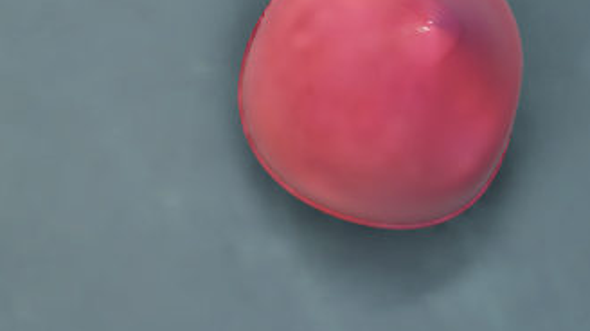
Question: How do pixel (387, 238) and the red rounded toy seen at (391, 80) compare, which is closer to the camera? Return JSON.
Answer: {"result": "red rounded toy seen at (391, 80)"}

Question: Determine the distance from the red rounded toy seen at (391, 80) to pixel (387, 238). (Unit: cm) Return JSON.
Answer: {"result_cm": 4.8}

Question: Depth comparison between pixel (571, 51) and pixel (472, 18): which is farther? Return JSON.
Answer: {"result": "pixel (571, 51)"}

